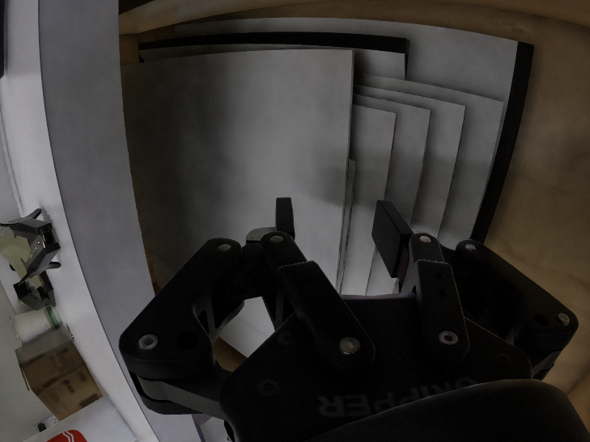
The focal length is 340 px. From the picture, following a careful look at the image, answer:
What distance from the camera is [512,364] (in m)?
0.072

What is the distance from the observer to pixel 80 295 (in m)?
0.184

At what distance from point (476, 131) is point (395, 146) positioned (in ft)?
0.140

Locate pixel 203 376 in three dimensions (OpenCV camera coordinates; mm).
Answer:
(-22, 38, 76)

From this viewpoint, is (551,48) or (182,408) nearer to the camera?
(182,408)

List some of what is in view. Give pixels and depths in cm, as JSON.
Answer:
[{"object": "black staple remover", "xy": [39, 248], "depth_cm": 17.2}, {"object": "white water bottle", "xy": [103, 421], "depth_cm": 39.3}]

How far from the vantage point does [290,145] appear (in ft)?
0.659

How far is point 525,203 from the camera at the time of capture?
0.150m

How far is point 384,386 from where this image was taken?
0.228 feet

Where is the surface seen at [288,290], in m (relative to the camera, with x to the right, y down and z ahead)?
(-0.002, 0.019, 0.094)

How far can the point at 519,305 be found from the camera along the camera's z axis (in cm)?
9.5

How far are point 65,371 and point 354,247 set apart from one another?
0.618 meters

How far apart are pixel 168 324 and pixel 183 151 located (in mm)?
225

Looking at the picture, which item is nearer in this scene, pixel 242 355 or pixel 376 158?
pixel 376 158

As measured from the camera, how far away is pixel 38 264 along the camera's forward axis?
17.6 centimetres

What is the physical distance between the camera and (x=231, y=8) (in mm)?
210

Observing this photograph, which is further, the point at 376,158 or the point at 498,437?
the point at 376,158

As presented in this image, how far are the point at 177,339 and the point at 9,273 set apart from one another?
771mm
